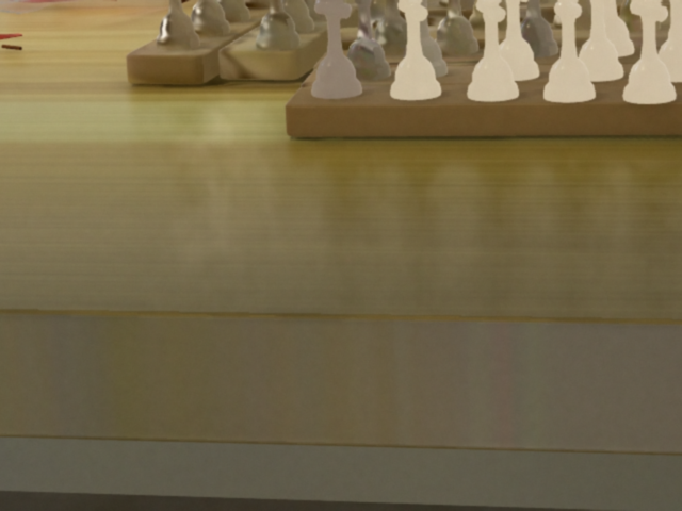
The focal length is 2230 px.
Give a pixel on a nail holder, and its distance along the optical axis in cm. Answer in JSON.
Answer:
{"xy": [172, 25], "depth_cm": 59.8}

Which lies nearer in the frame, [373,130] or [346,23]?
[373,130]

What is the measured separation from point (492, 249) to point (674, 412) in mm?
59

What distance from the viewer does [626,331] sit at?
38.4 centimetres

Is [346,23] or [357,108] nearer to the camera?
[357,108]

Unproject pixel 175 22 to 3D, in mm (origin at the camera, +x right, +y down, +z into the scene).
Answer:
(-45, -63, 598)

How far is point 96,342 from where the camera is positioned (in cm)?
40.3

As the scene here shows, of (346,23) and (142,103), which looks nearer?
(142,103)

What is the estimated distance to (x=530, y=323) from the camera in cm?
38.7

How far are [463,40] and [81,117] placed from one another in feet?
0.328

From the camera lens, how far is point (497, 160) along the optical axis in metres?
0.499

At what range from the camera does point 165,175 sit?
0.499 m

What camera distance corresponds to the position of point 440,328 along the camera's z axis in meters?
0.390

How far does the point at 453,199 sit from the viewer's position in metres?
0.467

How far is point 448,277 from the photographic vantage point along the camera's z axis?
0.412 meters

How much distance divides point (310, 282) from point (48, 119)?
168 millimetres

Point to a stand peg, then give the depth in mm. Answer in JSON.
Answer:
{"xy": [488, 69], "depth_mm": 518}

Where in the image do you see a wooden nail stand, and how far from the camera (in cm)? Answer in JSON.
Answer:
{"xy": [440, 119], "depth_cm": 51.9}

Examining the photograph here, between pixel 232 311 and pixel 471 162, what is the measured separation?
0.115 m

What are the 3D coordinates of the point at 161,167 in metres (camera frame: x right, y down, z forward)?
(-0.041, -0.020, 0.506)
